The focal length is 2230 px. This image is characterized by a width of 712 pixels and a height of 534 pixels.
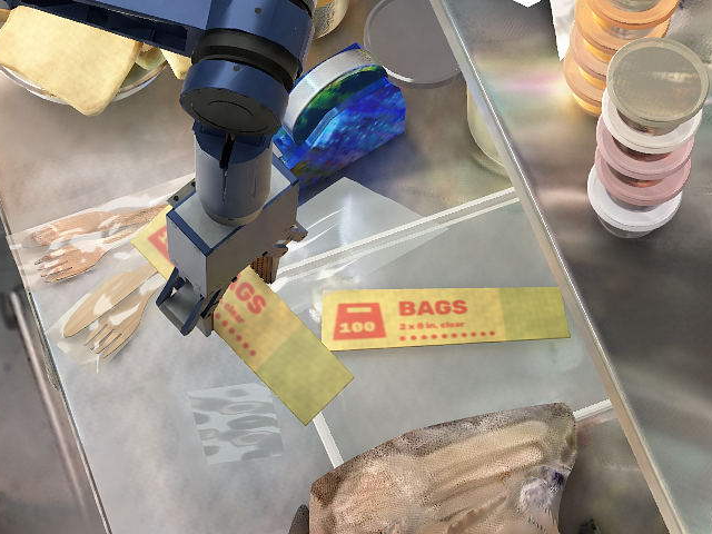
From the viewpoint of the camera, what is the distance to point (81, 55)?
1763mm

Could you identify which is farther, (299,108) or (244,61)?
(299,108)

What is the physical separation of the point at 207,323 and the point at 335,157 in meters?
0.261

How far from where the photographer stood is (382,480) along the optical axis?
1670 mm

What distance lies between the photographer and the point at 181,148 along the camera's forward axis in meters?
1.818

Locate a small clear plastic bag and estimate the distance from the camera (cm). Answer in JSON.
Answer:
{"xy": [235, 414], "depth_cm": 170.0}

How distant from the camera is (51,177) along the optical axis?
180.1 centimetres

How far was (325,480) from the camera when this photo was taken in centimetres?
166.4

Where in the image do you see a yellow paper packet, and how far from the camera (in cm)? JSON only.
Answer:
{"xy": [259, 340], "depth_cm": 161.0}

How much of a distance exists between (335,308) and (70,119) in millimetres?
279

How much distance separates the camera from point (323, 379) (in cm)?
160.2

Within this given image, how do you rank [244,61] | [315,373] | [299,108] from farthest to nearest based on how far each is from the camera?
[299,108]
[315,373]
[244,61]

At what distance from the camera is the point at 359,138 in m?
1.794

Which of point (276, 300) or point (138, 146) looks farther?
point (138, 146)

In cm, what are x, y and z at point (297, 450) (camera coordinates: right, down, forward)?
(-4.4, 13.9, 169.6)

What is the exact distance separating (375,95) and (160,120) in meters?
0.191

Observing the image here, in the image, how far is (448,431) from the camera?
1679 mm

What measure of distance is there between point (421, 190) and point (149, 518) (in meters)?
0.354

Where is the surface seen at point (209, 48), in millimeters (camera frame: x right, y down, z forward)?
(-85, -127, 1299)

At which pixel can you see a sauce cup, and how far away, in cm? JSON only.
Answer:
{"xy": [664, 88], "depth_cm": 130.0}
